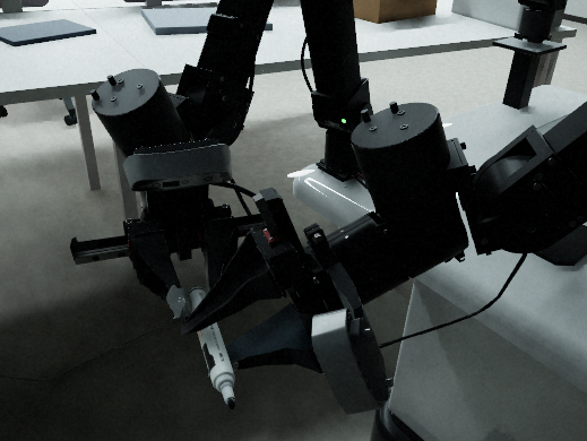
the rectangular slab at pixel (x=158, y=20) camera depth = 1494 mm
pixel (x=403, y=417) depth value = 1128 mm
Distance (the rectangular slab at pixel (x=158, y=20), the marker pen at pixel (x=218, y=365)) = 1337 mm
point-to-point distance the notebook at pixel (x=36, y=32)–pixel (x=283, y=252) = 1278 mm
